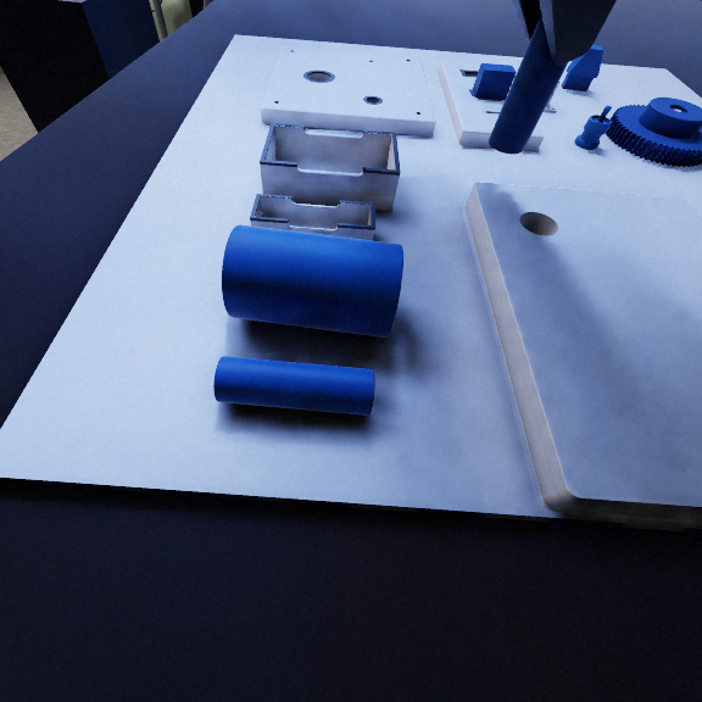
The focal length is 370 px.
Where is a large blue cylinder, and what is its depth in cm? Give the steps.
Location: (250, 283)
Endpoints: (222, 269), (400, 292)
Apparent size = sqrt((400 - 222)**2 + (292 - 269)**2) = 179 px
True size ~ 5.7 cm
Depth = focal length * true size / apparent size = 370 * 5.7 / 179 = 11.8 cm
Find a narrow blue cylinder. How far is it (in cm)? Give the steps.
Location: (276, 390)
Endpoints: (214, 378), (374, 392)
Apparent size = sqrt((374 - 214)**2 + (392 - 378)**2) = 161 px
True size ~ 4.9 cm
Depth = focal length * true size / apparent size = 370 * 4.9 / 161 = 11.3 cm
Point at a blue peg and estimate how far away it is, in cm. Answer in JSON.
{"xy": [522, 124], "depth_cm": 15.0}
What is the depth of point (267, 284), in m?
0.117
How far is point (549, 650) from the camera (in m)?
0.094
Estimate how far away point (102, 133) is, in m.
0.229
